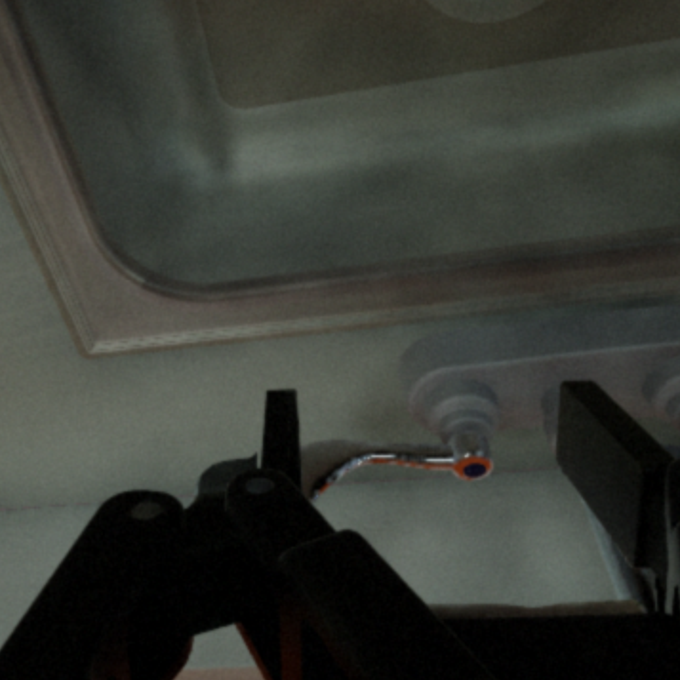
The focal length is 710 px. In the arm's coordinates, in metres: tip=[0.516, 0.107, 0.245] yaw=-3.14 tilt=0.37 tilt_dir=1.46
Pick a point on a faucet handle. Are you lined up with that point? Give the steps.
Faucet handle: at (477, 458)
Spot straight below the gripper: (357, 38)
Error right in the image ~ 0.046 m
Error up in the image ~ -0.128 m
Image right, in the arm's axes = (cos(yaw), sin(yaw)) = (cos(-3.14), sin(-3.14)) = (-1.000, -0.002)
Image up, in the arm's axes = (-sin(yaw), cos(yaw)) = (0.002, -1.000)
Move = error right * image right + error up * image up = 0.046 * (-1.000, -0.002) + (-0.128) * (0.002, -1.000) = (-0.046, 0.128) m
Goal = tip + move = (0.516, 0.107) + (-0.046, 0.128) = (0.470, 0.235) m
Distance to move = sqrt((-0.046)**2 + 0.128**2) = 0.136 m
Lined up (within 0.02 m)? 0.136 >= 0.02, so no
